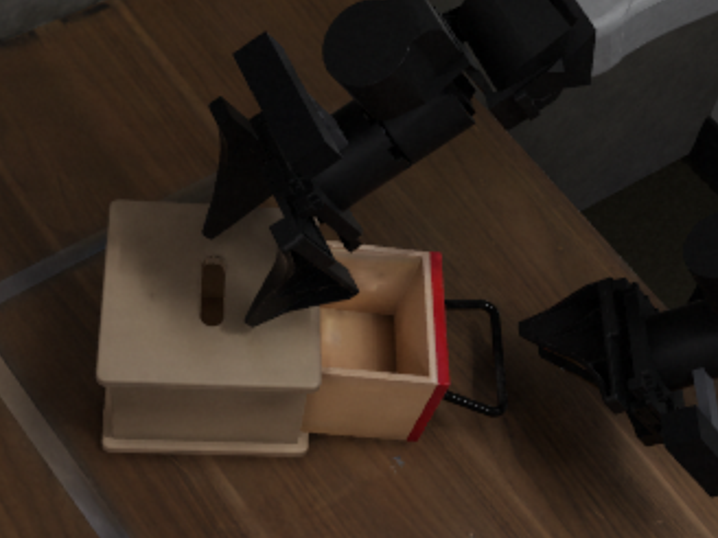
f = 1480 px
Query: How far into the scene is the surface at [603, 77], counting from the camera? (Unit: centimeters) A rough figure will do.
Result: 205
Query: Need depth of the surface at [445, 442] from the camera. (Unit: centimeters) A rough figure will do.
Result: 112
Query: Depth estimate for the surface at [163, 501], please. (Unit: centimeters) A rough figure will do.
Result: 107
